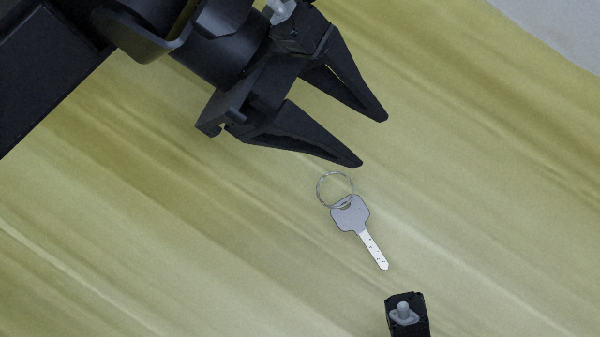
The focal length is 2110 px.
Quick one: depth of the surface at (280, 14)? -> 4.2 feet.
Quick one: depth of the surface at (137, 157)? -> 5.1 feet.
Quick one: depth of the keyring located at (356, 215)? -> 5.0 feet.
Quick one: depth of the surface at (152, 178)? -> 5.1 feet.
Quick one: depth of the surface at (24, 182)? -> 5.1 feet.
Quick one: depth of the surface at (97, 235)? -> 5.0 feet.
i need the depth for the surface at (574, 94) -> 5.1 feet.
